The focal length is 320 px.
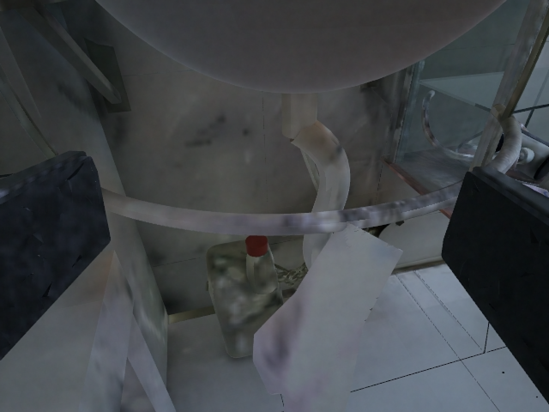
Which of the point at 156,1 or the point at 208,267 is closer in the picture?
the point at 156,1

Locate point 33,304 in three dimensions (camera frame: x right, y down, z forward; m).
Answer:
(-0.045, 0.018, 0.060)

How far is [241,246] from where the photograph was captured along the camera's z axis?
2.458 feet

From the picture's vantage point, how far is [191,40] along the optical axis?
0.669 feet

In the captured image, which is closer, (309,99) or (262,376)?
(309,99)

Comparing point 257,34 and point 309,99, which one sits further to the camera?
point 309,99

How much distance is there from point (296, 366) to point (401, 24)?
1.094ft

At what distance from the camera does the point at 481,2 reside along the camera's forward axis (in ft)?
0.606

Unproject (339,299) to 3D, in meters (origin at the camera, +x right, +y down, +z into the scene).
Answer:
(0.054, 0.079, 0.270)

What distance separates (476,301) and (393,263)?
0.165 meters

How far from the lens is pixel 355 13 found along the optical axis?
164mm

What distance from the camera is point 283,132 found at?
0.373 metres

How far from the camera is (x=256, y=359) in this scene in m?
0.419

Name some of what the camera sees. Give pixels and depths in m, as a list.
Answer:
- pale cloth (360, 264): 0.240 m

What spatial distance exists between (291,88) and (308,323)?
212 mm

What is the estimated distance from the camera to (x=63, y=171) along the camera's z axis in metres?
0.067

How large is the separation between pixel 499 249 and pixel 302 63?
0.579ft

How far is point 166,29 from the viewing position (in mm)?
202
